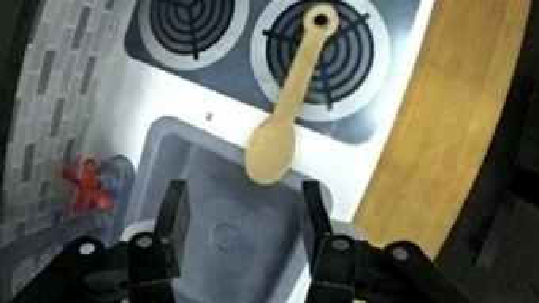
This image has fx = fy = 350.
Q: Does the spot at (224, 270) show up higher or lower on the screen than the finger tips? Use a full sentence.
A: In the photo, the spot at (224, 270) appears lower than the finger tips.
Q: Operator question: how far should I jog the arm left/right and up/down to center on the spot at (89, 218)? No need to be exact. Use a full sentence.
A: Relative to where the gripper currently aims, the spot at (89, 218) lies 0.16 m left and 0.12 m down.
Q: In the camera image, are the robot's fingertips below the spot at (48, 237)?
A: No.
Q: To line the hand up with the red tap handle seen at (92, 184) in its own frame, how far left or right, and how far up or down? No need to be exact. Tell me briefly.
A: Move the gripper 0.14 m left and 0.08 m down.
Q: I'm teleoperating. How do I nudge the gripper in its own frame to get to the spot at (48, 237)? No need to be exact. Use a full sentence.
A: The fingertips will meet the spot at (48, 237) after a gripper-frame move of 0.17 m left, 0.10 m down and 0.07 m forward.
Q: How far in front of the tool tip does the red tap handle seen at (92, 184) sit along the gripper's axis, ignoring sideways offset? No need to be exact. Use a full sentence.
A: The forward distance from the fingertips along the gripper's axis to the red tap handle seen at (92, 184) is 0.12 m.
